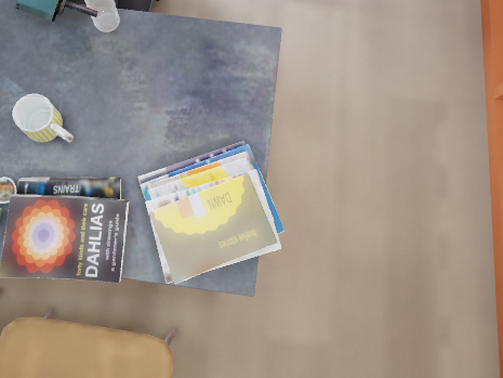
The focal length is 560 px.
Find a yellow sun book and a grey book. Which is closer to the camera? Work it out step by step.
Yellow sun book: at (227, 236), depth ≈ 103.8 cm
Grey book: at (167, 169), depth ≈ 115.8 cm
Depths: 103.8 < 115.8
Closer to the camera: yellow sun book
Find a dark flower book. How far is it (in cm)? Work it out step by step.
Location: (53, 227)
Opposite edges: (4, 235), (125, 240)
Size in pixels = √((125 − 4)² + (240 − 235)²) = 121 px
Actual size ≈ 23.5 cm
Depth = focal length × actual size / size in pixels = 560 × 23.5 / 121 = 108.8 cm
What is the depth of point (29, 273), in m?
1.07
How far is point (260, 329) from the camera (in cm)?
180.0
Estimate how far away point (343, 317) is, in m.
1.82
